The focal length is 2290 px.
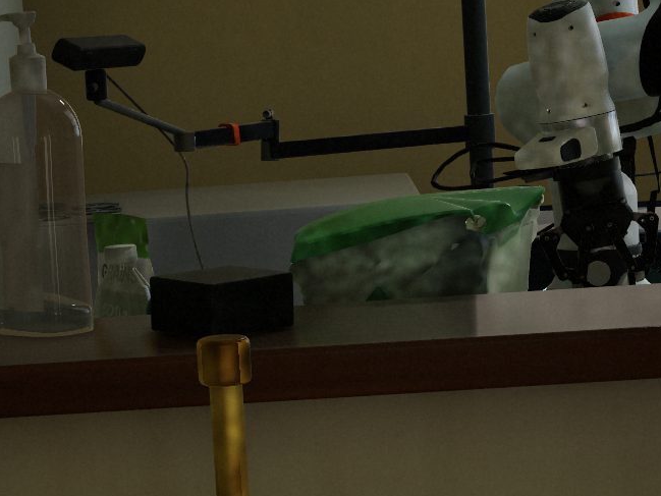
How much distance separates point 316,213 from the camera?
409.1 centimetres

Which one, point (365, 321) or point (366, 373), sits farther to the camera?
point (365, 321)

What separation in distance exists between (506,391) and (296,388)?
0.581 ft

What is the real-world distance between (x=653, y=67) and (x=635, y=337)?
926 mm

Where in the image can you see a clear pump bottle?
(39, 190)

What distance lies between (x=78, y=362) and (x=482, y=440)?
32.8 cm

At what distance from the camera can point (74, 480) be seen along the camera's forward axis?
1.830m

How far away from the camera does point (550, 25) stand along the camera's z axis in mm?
2591

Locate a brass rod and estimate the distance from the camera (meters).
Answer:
[232, 479], 1.375 meters

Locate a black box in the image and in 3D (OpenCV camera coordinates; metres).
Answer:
(206, 291), at (-0.099, 0.035, 1.833)

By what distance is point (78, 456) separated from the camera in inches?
71.97

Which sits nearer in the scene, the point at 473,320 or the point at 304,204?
the point at 473,320

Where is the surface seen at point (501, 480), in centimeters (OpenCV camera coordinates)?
(13.7, 18.6, 183.0)

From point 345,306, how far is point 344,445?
19.6 cm

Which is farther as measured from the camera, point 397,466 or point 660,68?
point 660,68

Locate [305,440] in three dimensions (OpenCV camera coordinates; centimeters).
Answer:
(-2.0, 15.4, 182.7)

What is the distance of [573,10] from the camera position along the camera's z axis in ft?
8.512

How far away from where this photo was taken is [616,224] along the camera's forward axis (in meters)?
2.638

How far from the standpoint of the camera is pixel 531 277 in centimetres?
323.9

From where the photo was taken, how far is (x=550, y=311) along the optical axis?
6.167 ft
